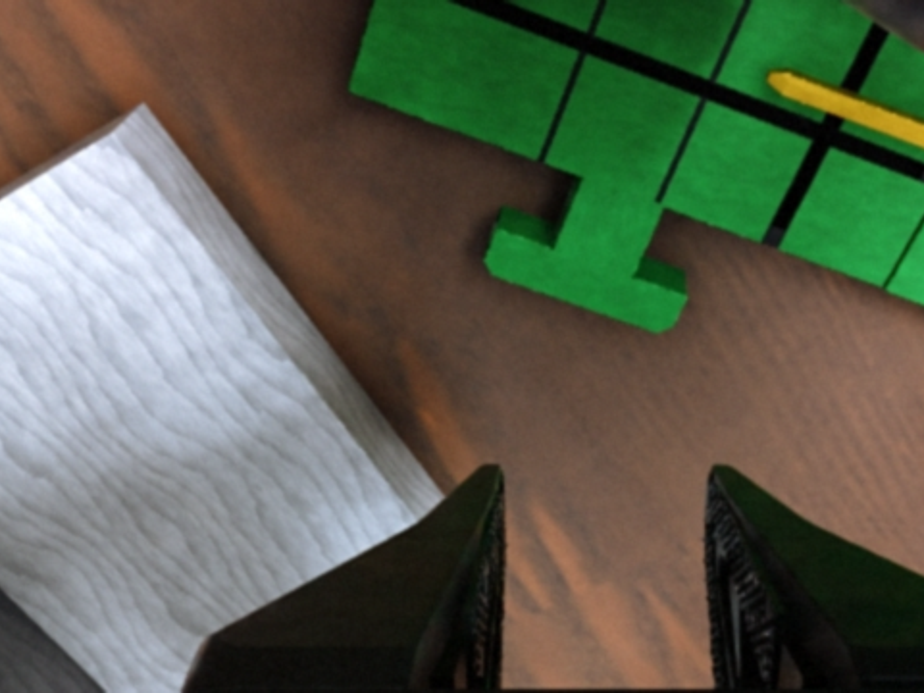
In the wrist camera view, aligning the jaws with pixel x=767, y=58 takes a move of 3.7 cm to the right and 3.8 cm up.
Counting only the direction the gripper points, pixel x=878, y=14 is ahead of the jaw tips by 1.9 cm.
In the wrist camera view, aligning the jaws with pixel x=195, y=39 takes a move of 9.0 cm to the left and 3.7 cm up.
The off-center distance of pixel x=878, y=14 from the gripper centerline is 3.7 cm to the right.
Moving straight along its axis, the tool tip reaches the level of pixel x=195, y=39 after 12.9 cm.
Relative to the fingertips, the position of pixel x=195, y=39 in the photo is higher.
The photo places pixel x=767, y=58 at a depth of 25.8 cm.
